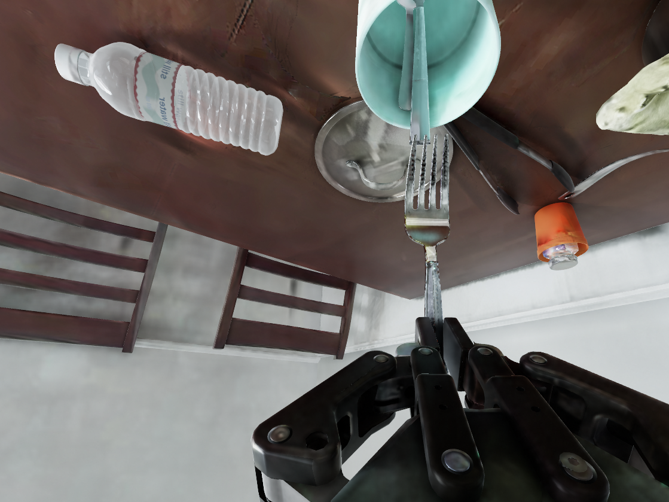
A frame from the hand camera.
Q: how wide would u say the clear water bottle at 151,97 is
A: ~0.062 m
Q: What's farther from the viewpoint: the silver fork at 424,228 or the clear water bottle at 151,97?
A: the clear water bottle
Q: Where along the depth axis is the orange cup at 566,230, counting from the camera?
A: ~0.515 m
